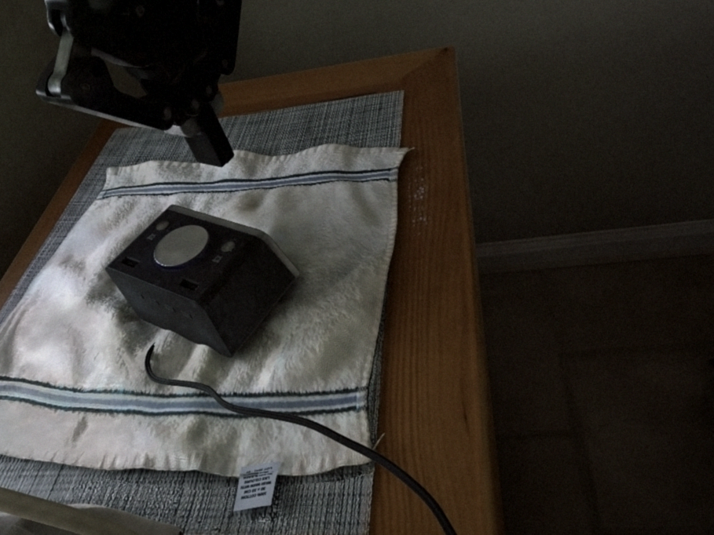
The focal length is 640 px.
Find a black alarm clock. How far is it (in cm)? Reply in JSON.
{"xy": [190, 273], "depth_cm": 42.0}
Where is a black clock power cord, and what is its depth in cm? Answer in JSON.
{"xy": [359, 448], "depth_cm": 27.7}
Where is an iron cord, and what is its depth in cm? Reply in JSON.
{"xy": [91, 525], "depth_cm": 21.7}
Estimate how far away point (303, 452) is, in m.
0.383
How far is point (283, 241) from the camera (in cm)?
51.8
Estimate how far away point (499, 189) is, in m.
1.194
